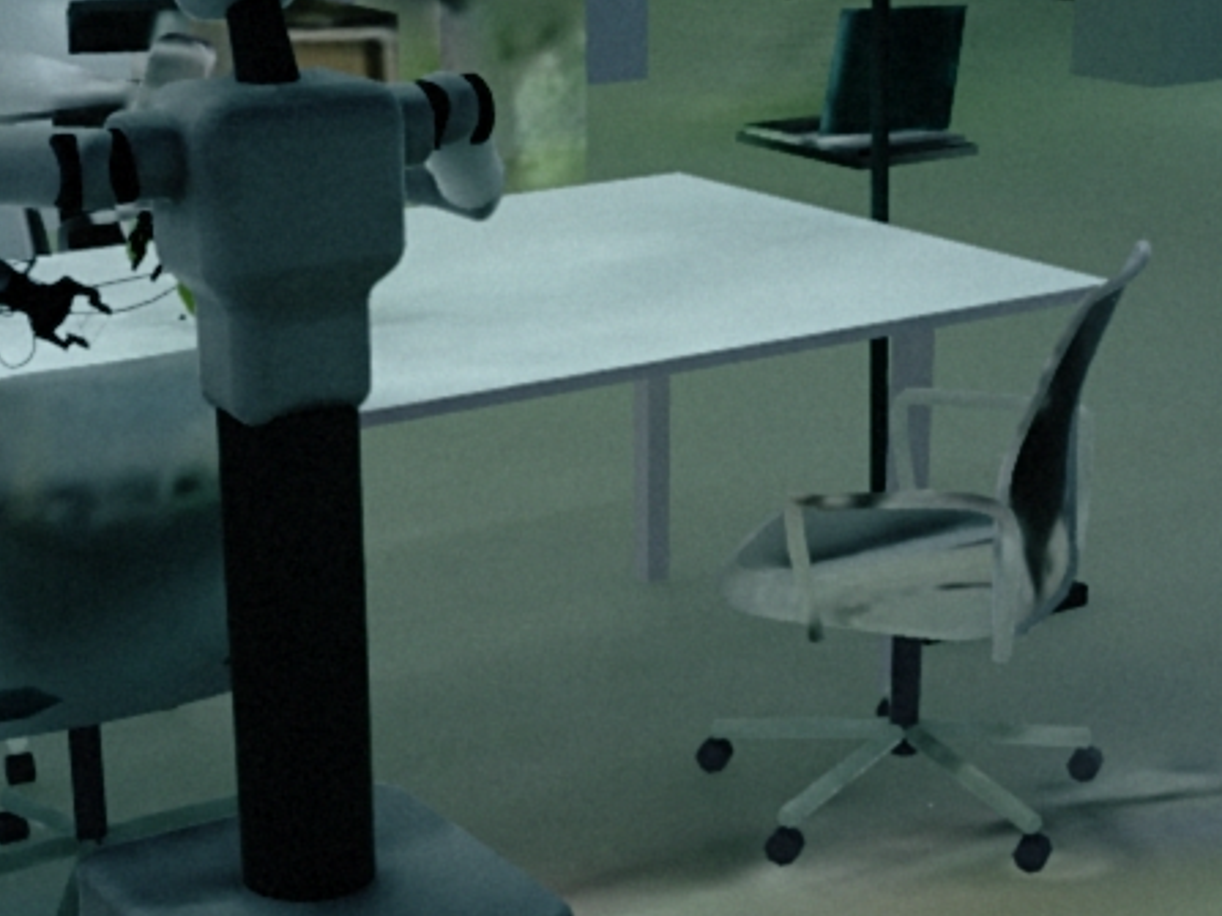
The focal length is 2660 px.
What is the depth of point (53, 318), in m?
3.49
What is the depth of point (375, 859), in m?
3.35
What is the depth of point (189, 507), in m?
3.47
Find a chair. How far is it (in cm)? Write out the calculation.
Position in the image: (843, 559)
Edges: (749, 533), (1076, 564)
Apparent size = √((1076 - 749)² + (564 - 533)²) = 328 px
Actual size ≈ 50.7 cm
Depth = focal length × actual size / apparent size = 2660 × 50.7 / 328 = 411.2 cm
